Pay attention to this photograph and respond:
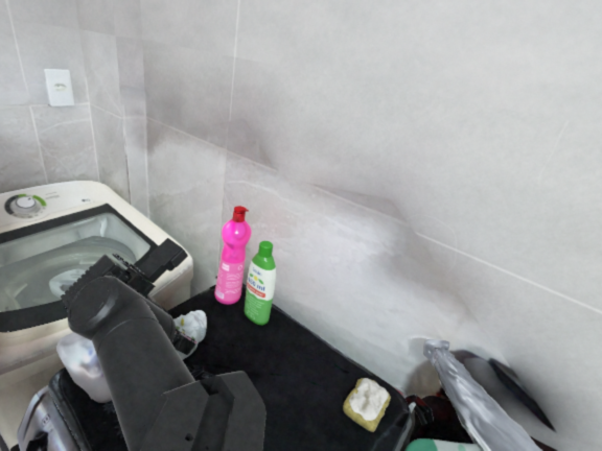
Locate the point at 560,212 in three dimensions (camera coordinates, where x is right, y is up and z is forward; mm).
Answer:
(376, 19, 520)

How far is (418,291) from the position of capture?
2.242 ft

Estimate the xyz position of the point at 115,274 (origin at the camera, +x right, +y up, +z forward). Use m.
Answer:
(-0.270, -0.071, 0.426)

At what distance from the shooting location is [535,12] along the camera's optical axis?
467 mm

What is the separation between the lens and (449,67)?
0.537 meters

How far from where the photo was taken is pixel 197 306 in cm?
76.9

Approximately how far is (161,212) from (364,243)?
83.6 centimetres

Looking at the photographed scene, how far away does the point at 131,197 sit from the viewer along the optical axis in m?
1.134

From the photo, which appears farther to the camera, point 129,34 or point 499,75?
point 129,34

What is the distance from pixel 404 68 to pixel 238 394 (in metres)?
0.564

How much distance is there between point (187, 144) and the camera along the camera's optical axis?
38.12 inches

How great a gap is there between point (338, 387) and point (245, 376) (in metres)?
0.446

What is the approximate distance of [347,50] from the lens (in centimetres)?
61.4

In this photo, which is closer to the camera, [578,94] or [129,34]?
[578,94]

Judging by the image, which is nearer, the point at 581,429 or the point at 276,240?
the point at 581,429

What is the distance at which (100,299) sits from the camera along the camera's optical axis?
34.0 cm

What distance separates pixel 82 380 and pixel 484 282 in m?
0.716
